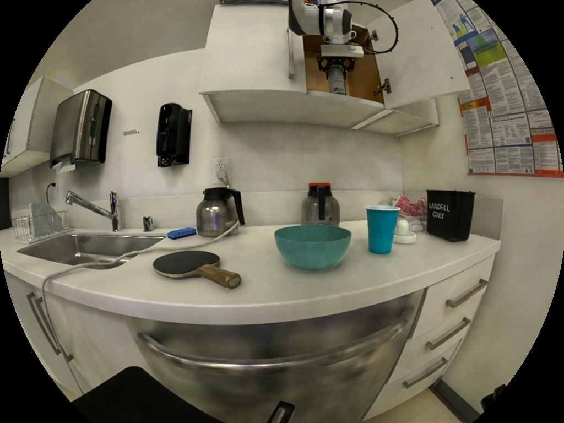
Q: Tell me if the black landfill bin near <443, 209> is beyond 40 cm from the camera.
A: Yes.
Q: Tell me if the surface at <130, 316> is beyond 40 cm from the camera.
A: No.
Q: Tell me if the black ping pong paddle near <185, 259> is beyond 23 cm from the camera.
A: Yes.
Q: Tell me if the cabinet door near <266, 57> is beyond 30 cm from the camera.
A: Yes.
Q: Tell me if the surface at <136, 235> is beyond 100 cm from the camera.
A: No.
